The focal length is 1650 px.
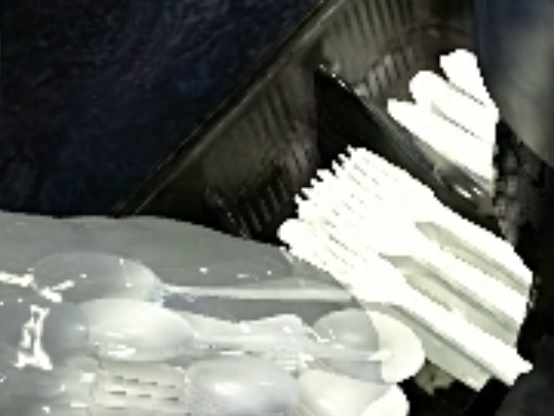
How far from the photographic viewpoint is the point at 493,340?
2.253ft

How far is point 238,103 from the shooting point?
746 millimetres

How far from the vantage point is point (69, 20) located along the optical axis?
89.8cm

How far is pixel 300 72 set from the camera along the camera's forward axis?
768 millimetres

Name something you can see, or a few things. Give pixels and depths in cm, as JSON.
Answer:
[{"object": "disposable fork", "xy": [398, 195], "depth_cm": 73.8}]

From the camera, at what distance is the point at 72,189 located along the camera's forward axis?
831 mm

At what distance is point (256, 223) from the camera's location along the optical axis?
0.783 meters

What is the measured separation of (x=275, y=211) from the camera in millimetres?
791
